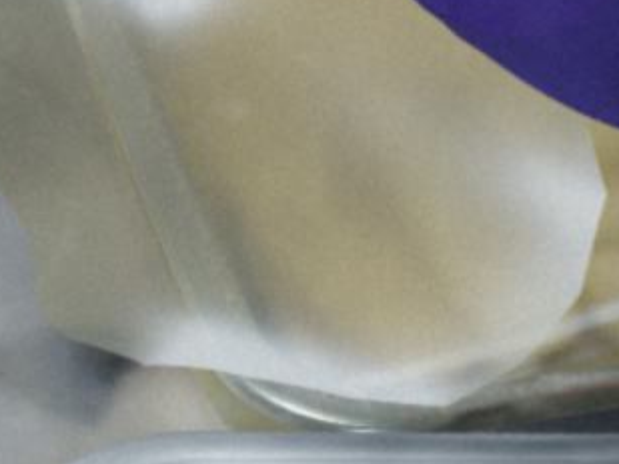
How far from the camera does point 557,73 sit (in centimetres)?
39.2

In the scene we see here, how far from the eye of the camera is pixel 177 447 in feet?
2.389

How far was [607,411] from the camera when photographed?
2.517 ft

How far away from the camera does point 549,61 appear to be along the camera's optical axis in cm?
39.0

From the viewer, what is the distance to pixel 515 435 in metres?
0.732

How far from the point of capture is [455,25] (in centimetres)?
39.5

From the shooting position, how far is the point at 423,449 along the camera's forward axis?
728 millimetres

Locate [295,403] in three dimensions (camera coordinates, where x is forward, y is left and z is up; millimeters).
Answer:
(745, 3, -34)

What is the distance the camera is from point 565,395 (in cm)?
74.8

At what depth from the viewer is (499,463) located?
72.6 centimetres
